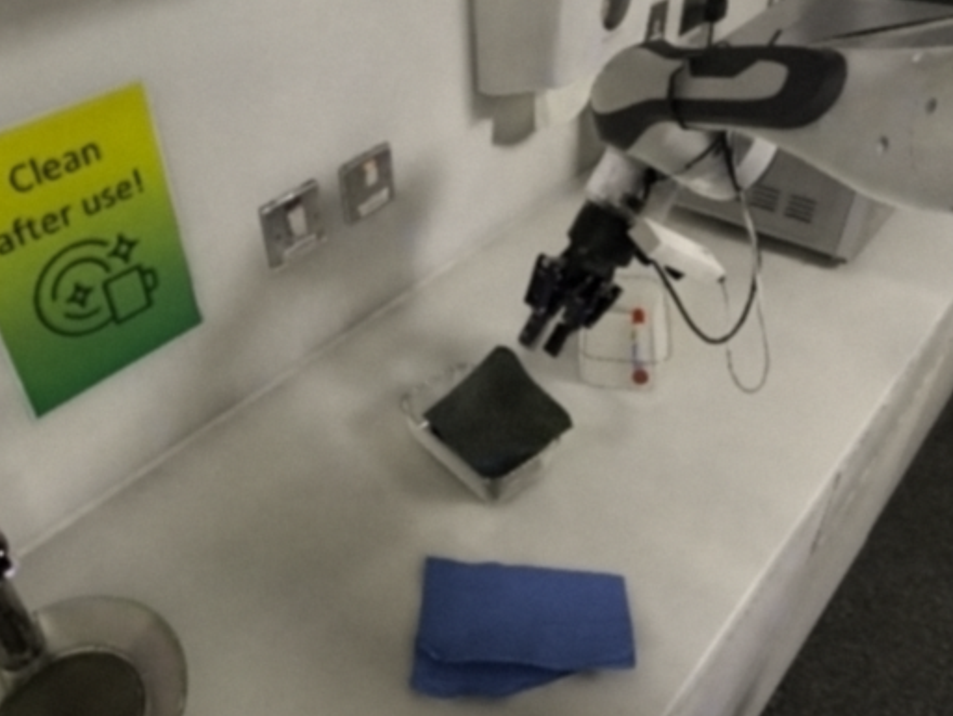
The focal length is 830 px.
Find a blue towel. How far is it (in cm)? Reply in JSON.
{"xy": [576, 614], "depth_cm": 76.9}
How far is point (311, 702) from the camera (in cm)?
72.4
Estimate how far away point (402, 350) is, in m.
1.100
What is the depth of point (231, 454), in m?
0.967
